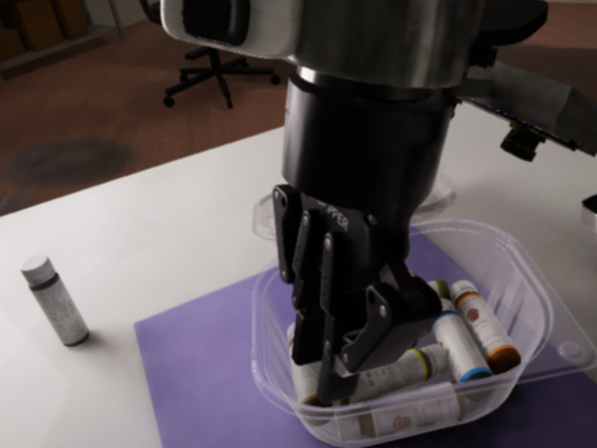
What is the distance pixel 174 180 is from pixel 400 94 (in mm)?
505

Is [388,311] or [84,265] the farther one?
[84,265]

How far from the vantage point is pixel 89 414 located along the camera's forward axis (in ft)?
1.31

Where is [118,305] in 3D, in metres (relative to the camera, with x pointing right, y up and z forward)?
(-0.155, -0.071, 0.501)

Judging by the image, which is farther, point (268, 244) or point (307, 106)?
point (268, 244)

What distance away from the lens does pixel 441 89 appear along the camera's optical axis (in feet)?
0.83

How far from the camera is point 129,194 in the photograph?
2.237 ft

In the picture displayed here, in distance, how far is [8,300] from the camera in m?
0.54

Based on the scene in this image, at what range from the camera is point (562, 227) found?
0.48m

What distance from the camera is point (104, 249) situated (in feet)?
1.92

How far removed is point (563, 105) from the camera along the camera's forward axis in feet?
0.74

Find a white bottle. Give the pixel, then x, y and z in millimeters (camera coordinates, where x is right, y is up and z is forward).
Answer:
(67, 321), at (-179, -77, 451)

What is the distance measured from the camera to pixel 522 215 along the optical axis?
1.662 feet

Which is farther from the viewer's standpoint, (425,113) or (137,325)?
(137,325)

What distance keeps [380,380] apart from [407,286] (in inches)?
4.41

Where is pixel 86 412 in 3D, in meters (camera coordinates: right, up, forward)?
(-0.147, -0.132, 0.402)

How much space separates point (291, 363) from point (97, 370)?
0.528 feet

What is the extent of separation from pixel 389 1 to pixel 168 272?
1.272 feet
